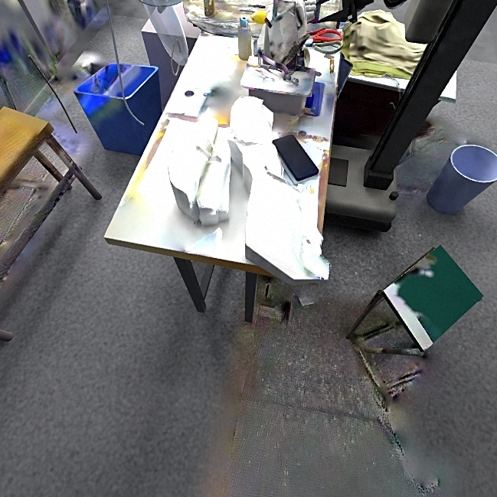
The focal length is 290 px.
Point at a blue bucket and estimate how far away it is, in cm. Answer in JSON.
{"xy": [466, 161], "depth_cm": 166.4}
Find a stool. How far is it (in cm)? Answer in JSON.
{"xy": [426, 314], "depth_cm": 101.3}
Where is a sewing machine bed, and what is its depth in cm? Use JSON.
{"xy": [250, 80], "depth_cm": 85.0}
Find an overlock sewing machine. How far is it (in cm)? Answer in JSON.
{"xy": [287, 33], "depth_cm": 78.4}
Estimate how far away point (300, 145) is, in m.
0.869
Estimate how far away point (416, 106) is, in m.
1.174
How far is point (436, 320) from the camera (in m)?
1.001
